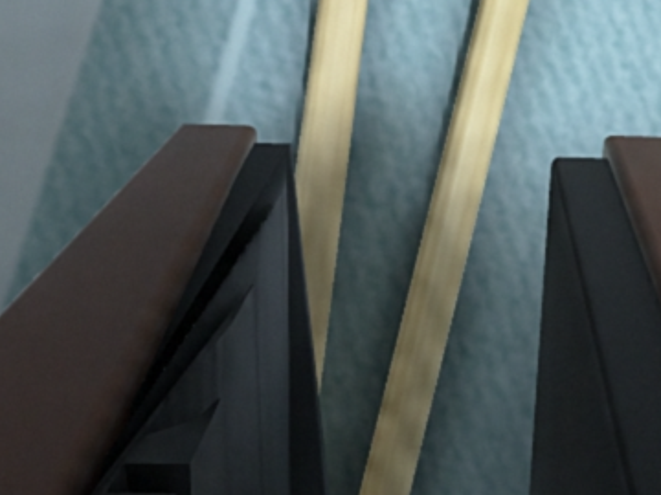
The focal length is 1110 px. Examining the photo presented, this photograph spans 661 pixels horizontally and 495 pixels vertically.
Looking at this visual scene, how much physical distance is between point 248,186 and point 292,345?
12 millimetres

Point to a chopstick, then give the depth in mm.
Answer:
(498,65), 110 mm

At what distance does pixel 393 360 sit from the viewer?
109mm

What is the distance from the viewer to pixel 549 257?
59 millimetres

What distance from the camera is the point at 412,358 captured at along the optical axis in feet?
0.352

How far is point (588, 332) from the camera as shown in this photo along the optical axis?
43 mm

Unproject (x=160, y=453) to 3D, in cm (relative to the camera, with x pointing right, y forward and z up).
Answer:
(-0.5, 3.6, -0.6)

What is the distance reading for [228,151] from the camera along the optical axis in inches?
2.28

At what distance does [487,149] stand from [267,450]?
62 mm

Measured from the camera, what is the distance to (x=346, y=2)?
10.9cm

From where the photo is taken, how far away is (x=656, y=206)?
5.1 centimetres

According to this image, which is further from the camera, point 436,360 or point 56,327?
point 436,360

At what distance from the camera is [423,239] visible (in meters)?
0.110

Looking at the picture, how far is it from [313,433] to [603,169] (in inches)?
0.92

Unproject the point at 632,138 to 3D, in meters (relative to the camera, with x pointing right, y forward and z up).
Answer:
(0.017, 0.059, 0.006)

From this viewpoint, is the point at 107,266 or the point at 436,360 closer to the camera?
the point at 107,266
